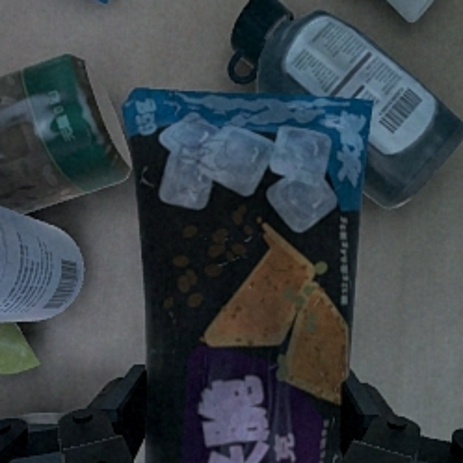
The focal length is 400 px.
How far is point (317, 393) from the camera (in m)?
0.125
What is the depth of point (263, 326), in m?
0.124
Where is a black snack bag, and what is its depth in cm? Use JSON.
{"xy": [257, 406], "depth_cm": 12.1}
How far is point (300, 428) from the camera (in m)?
0.122
